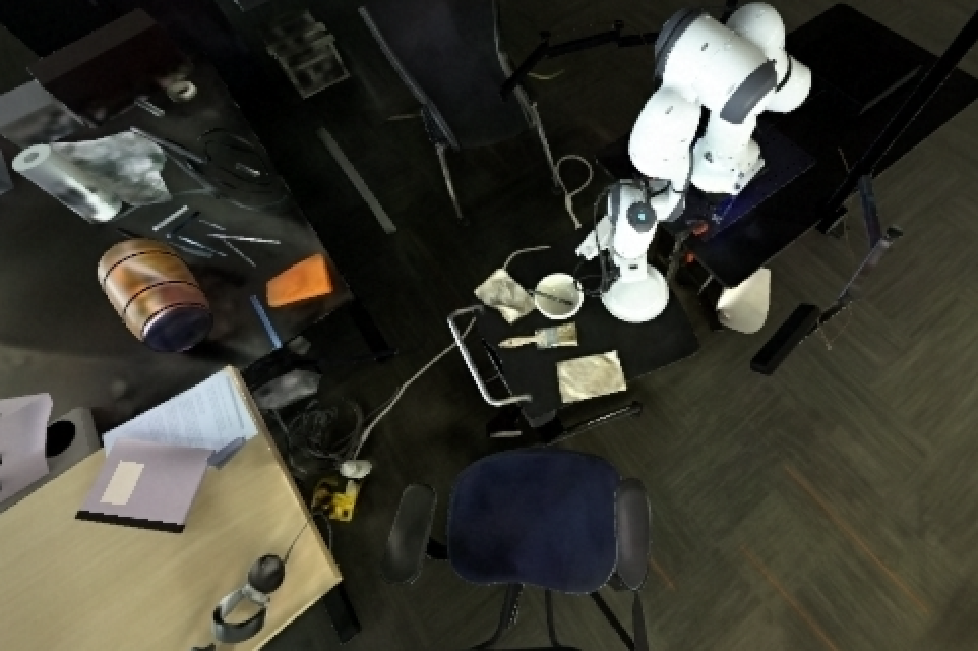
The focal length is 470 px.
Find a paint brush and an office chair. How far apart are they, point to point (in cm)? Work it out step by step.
Paint brush: pixel (568, 338), depth ≈ 126.8 cm
Office chair: pixel (570, 507), depth ≈ 128.2 cm
Difference across the image ≈ 46.2 cm
Depth difference = 128.2 − 126.8 = 1.4 cm
Total distance = √(difference across the image² + depth difference²) = √(46.2² + 1.4²) = 46.2 cm
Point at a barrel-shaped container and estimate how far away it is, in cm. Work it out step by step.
Location: (155, 302)
Edges: (123, 242), (187, 347)
Size in pixels = √((187 − 123)² + (347 − 242)²) = 123 px
Real size ≈ 37.5 cm
Depth = focal length × real size / size in pixels = 470 × 37.5 / 123 = 143.3 cm
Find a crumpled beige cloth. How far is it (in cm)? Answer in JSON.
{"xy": [497, 285], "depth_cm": 135.5}
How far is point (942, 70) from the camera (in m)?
0.90
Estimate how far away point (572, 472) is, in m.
1.32
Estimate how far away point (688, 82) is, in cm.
78.0
